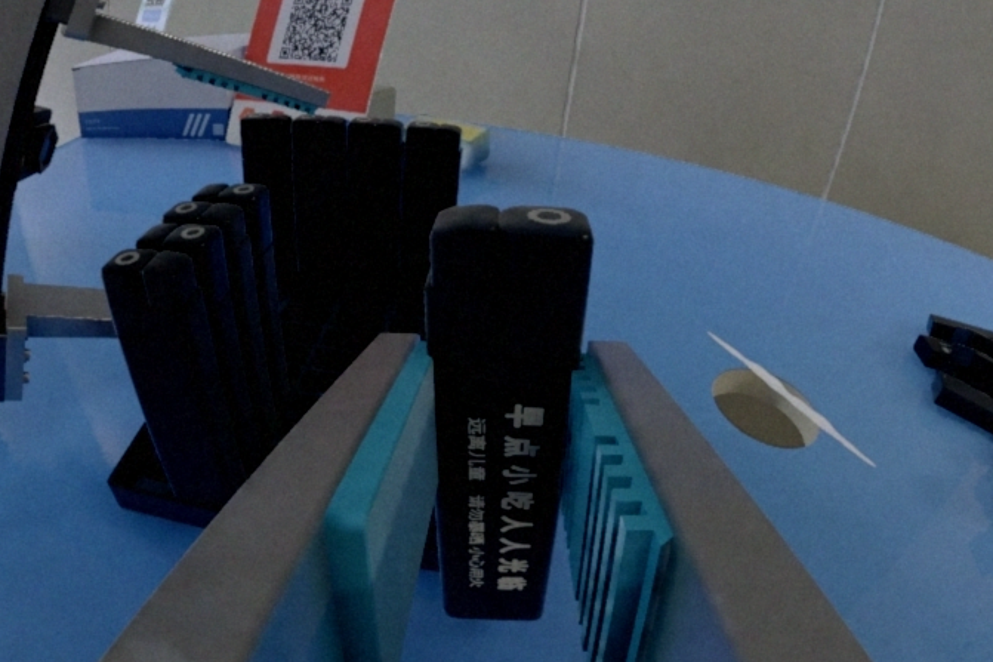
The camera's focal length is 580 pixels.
how much to move the arm left or right and up or down so it lines up with the standing lighter seen at 370,218
Answer:
Correction is 1.9 inches to the left and 0.9 inches up.
If we only count the gripper's forward direction, how far is the standing lighter seen at 370,218 from the fingertips?
Answer:
About 5.2 inches.
